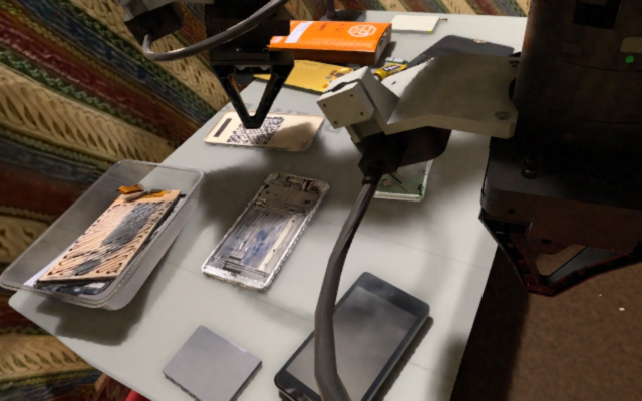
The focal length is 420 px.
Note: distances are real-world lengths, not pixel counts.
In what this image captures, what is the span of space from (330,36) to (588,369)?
0.496m

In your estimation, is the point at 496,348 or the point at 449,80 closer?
the point at 449,80

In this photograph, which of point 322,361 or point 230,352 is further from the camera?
point 230,352

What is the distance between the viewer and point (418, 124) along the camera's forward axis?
0.172 m

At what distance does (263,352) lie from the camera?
1.011 ft

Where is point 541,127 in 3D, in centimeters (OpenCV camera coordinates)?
(7.9, -2.6, 15.2)

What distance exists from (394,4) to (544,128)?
2.942 feet

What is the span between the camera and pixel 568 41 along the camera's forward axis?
0.129 metres

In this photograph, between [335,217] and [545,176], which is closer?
[545,176]

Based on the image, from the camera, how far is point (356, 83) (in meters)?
0.167

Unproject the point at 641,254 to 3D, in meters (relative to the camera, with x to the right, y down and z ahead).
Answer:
(0.126, 0.021, 0.166)

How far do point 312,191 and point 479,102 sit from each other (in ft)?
0.867

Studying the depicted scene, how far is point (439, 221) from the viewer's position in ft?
1.228

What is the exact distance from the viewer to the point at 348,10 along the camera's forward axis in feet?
2.456

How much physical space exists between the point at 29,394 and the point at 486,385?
1.382 feet

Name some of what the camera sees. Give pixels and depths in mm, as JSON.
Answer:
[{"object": "grey battery", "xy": [232, 367], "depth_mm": 298}]

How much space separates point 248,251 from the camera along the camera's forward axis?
37.5 cm

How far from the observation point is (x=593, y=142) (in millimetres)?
143
